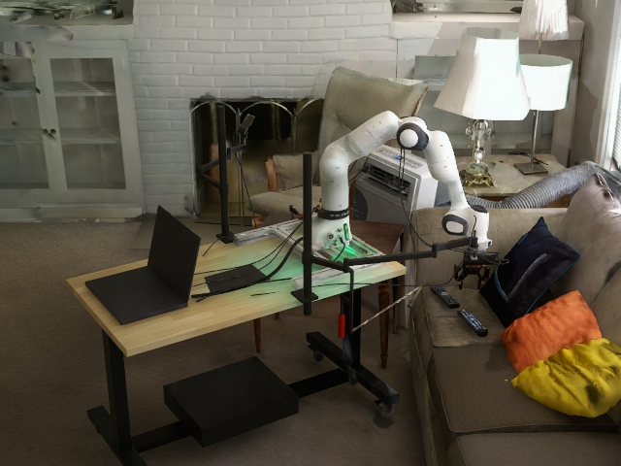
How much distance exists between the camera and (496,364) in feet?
11.62

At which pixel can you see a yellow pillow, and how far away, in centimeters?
(582, 367), 320.9 centimeters

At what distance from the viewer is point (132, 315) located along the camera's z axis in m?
3.35

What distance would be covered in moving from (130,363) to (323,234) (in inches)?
49.89

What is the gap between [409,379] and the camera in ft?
14.18

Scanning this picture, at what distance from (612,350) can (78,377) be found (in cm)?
239.5

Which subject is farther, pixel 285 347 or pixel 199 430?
pixel 285 347

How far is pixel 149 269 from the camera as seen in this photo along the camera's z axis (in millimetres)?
3684

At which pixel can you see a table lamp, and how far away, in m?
(494,61), 4.582 m

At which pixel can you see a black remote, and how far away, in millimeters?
(484,332), 3769 millimeters

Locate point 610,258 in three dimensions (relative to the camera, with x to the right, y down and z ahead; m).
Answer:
(1.146, 0.098, 3.626)

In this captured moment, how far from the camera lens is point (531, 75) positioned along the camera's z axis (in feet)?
15.72

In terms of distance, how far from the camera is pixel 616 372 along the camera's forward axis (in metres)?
3.11

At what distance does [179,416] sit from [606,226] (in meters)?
1.86

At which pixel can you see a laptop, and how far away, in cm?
[152,289], 352.9 cm

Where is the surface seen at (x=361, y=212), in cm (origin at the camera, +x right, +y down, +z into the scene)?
(25.5, -10.5, 476.6)

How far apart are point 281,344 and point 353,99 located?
58.66 inches

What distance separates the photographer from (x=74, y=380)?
14.213 ft

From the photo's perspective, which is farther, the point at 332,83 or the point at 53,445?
the point at 332,83

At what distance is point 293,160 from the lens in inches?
207.72

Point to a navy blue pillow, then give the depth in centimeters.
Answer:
[528, 263], 382.8 centimeters

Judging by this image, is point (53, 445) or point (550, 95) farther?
point (550, 95)
